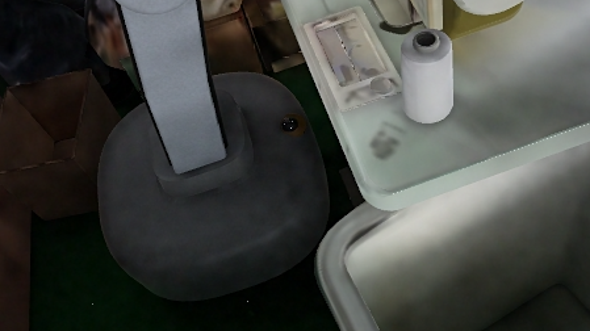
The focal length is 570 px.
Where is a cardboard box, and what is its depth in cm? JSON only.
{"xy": [71, 118], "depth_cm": 180.2}
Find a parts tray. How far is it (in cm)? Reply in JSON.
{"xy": [371, 79], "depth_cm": 76.8}
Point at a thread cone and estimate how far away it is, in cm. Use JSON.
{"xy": [423, 93], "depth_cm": 66.3}
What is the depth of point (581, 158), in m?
0.953
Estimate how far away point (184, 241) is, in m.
1.245
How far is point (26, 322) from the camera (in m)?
1.485
